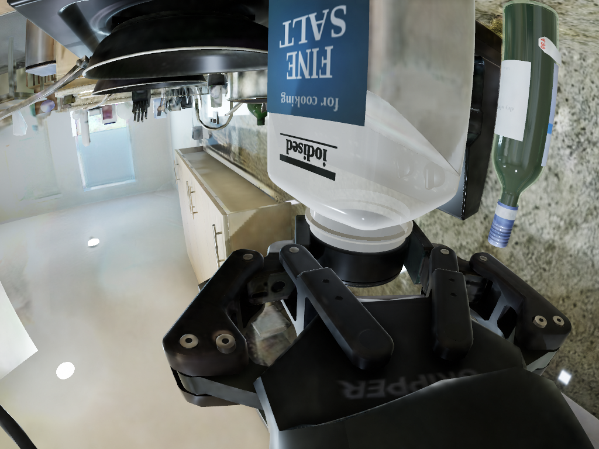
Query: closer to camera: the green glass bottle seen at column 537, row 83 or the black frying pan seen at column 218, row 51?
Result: The green glass bottle.
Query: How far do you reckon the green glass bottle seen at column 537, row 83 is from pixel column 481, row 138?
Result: Approximately 8.3 inches.
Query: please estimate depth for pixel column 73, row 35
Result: Approximately 8.5 inches.
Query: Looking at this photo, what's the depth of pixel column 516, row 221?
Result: Approximately 17.4 inches.
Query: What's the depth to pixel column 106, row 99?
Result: Approximately 28.2 inches.
